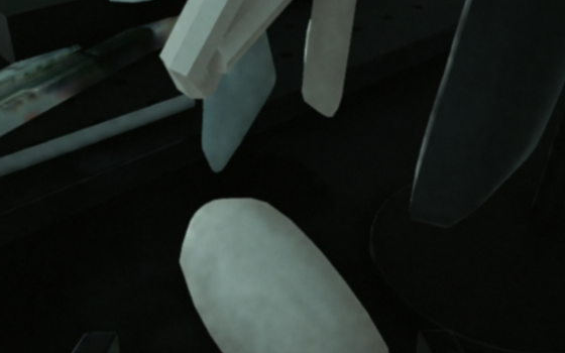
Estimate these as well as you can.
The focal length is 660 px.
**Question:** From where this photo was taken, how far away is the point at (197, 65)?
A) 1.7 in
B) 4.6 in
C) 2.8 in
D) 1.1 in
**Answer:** B

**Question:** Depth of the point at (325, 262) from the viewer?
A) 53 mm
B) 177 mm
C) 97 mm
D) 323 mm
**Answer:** B

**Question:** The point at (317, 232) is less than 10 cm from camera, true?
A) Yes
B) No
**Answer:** B

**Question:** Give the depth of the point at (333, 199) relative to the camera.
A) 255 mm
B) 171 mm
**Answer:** A

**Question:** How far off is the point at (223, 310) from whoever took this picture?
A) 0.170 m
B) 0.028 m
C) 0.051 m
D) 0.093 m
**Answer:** A

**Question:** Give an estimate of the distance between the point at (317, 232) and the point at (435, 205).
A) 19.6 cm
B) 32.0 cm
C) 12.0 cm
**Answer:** C

